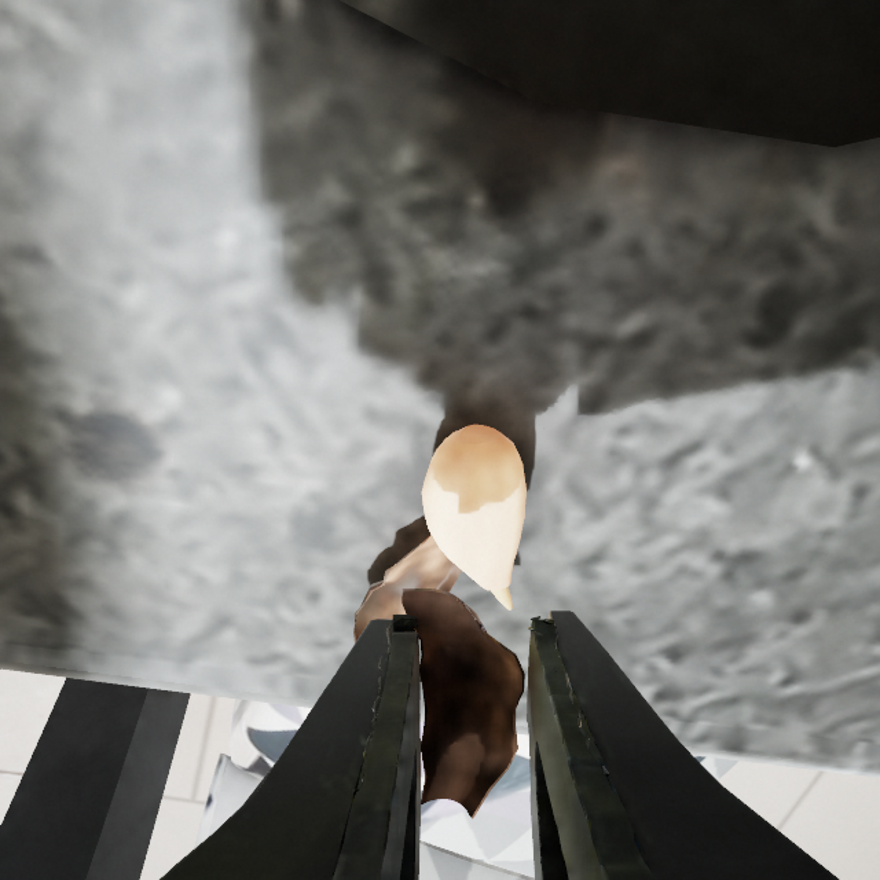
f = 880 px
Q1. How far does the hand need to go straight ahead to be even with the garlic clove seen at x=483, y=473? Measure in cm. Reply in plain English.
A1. To be level with the garlic clove seen at x=483, y=473, the gripper must still advance 2.5 centimetres.

